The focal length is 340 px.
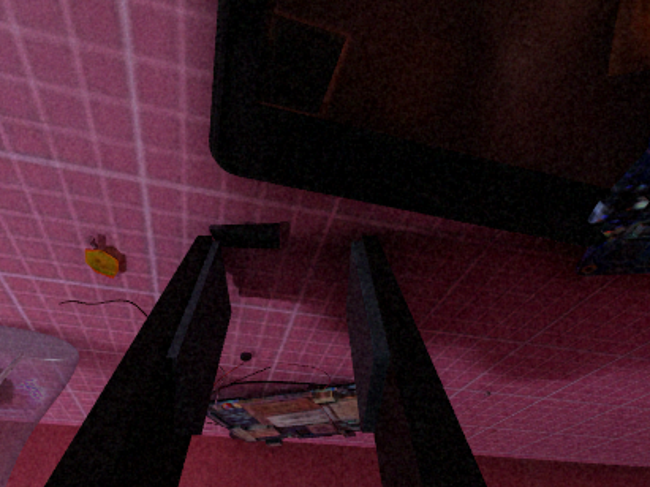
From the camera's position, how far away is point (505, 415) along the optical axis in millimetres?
216

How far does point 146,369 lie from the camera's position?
6.0 centimetres

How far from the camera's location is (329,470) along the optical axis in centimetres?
25.4

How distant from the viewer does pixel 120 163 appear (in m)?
0.08

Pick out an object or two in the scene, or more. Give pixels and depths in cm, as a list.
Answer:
- blue circuit board (325,416): 19.2 cm

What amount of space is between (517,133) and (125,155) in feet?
0.29

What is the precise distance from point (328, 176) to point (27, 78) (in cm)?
6.5

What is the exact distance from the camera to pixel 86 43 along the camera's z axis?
0.06m

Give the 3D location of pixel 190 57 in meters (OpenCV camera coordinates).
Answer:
(-0.026, -0.037, 0.063)

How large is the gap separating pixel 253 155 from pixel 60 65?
0.135 ft

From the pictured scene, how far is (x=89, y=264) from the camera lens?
0.10m

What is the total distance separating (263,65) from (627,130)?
7.6cm

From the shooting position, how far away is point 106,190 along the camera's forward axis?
0.09 m

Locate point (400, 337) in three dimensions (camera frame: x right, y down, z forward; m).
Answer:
(0.014, 0.018, 0.068)

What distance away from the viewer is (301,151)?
0.07m

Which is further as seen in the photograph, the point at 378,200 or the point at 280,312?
the point at 280,312

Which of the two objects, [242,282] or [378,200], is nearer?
[378,200]

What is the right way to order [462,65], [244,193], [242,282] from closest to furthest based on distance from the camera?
[462,65], [244,193], [242,282]
